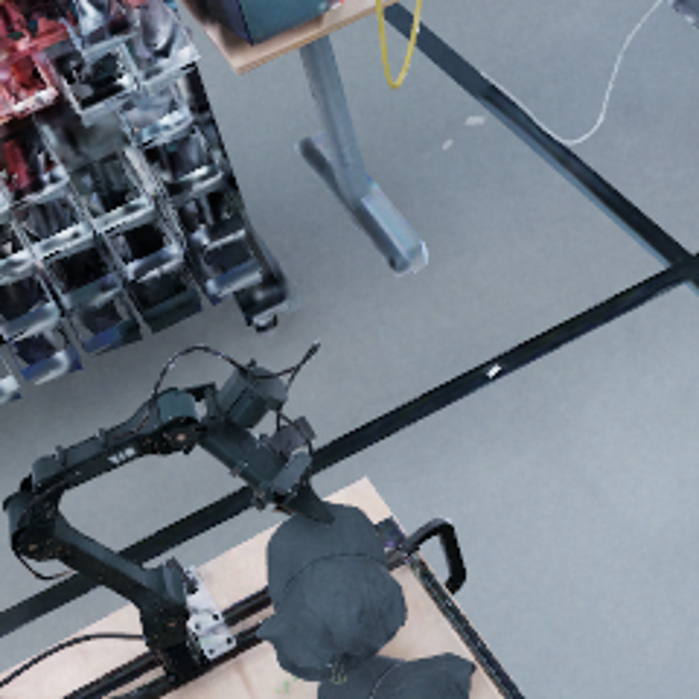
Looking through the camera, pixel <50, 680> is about 2.4 m away.
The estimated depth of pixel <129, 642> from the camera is 2.4 m.
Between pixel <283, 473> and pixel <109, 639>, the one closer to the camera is pixel <283, 473>.
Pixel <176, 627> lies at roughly 2.2 m from the camera.
